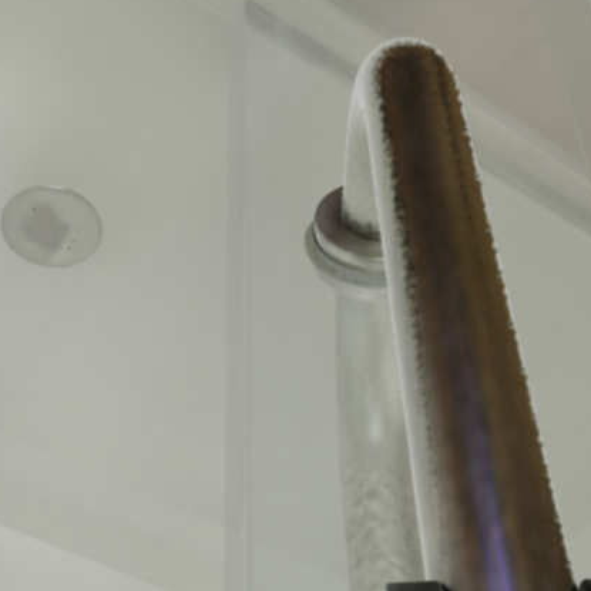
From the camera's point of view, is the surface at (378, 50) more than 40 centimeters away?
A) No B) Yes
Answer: A) No
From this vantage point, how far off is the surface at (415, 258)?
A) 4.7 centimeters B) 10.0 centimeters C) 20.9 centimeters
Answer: C) 20.9 centimeters
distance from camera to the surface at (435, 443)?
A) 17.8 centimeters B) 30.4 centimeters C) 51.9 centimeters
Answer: A) 17.8 centimeters
